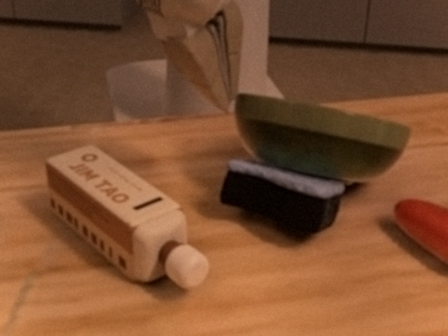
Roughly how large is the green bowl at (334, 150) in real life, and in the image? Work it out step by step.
Real span ≈ 16.9 cm
Opposite edges: (235, 124), (399, 158)
Span in pixels = √((399 - 235)² + (158 - 124)²) = 167 px
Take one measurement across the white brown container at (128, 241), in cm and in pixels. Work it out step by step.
Real span ≈ 7.8 cm
Opposite edges: (88, 242), (135, 175)
Span in pixels = √((135 - 88)² + (242 - 175)²) = 82 px
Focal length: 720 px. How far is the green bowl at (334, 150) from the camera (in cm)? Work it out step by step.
Distance = focal length × real span / span in pixels = 720 × 16.9 / 167 = 72.9 cm
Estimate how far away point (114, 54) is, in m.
2.429
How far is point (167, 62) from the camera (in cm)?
120.7
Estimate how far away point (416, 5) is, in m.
2.380
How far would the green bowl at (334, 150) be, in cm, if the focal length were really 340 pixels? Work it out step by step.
Distance = focal length × real span / span in pixels = 340 × 16.9 / 167 = 34.4 cm
